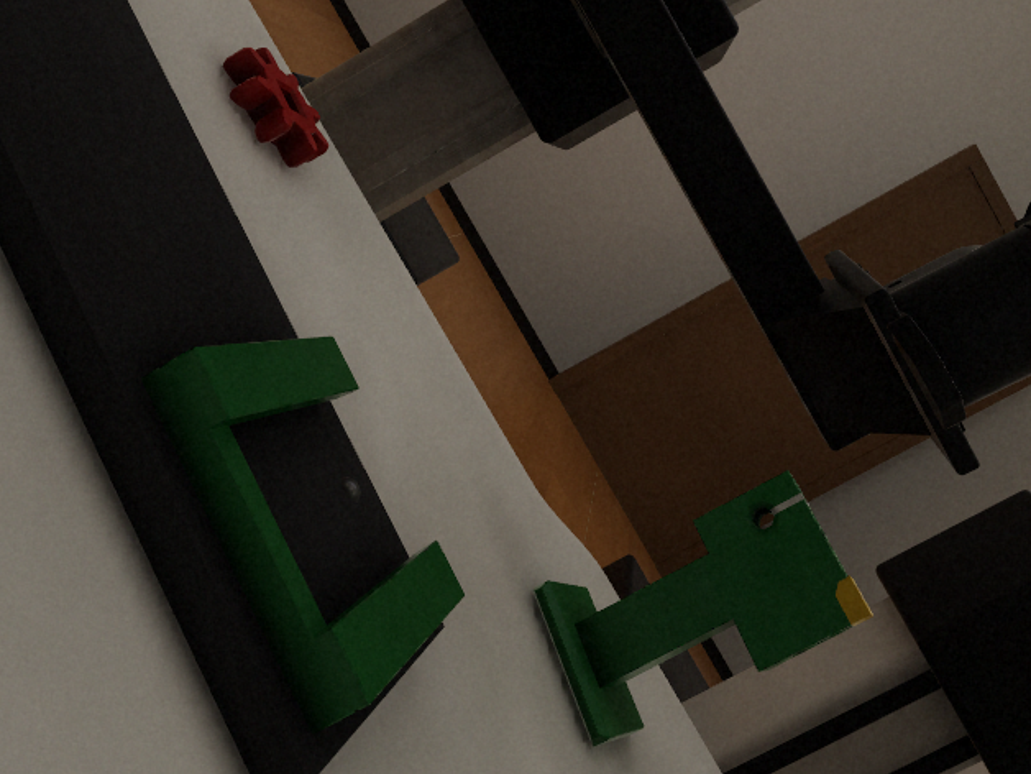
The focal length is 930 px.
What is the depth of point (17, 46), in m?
0.17
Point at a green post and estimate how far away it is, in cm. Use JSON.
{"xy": [797, 574], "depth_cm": 27.8}
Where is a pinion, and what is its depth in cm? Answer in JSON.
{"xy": [289, 119], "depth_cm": 27.8}
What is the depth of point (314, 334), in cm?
24.2
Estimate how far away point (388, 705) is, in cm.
18.3
